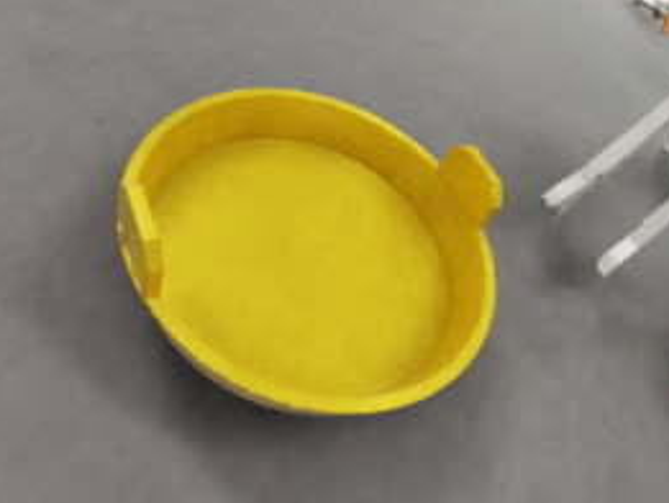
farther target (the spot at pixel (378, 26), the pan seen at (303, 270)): The spot at pixel (378, 26)
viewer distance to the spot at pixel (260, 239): 0.130 metres
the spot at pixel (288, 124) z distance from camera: 0.150 metres
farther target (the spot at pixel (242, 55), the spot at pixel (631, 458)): The spot at pixel (242, 55)
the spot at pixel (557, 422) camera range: 0.150 metres
